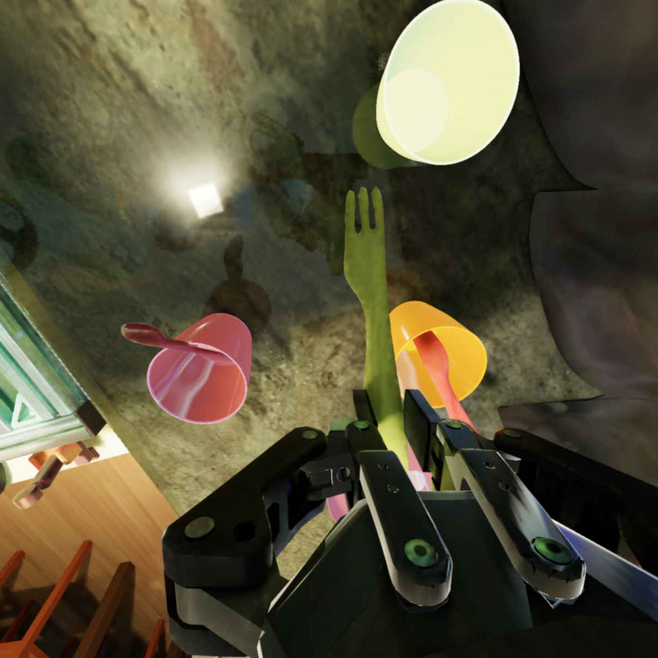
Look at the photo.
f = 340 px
Find the depth of the yellow cup at (428, 75).
~0.253 meters

Work out whether the surface at (148, 244) or the surface at (394, 423) is the more distant one.
the surface at (148, 244)

how far away is the yellow-green utensil at (368, 265) from the camera in this shot
~0.178 meters

Depth of the pink utensil at (142, 332) from the viewer?
~0.192 meters

Please compare the surface at (656, 71) and the surface at (171, 620) and say which is nearer to the camera.
the surface at (171, 620)

Which is farther from the spot the photo was taken from, the surface at (385, 213) or the surface at (629, 537)?
the surface at (385, 213)

Please tell me the depth of the surface at (400, 225) as seen from the camera.
~0.298 meters

